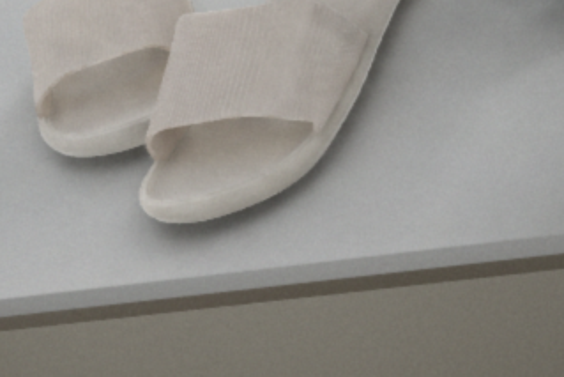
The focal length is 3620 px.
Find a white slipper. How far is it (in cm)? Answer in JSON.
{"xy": [320, 50], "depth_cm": 183.4}
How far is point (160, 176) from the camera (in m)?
1.845
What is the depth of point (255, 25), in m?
1.845
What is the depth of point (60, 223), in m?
1.876
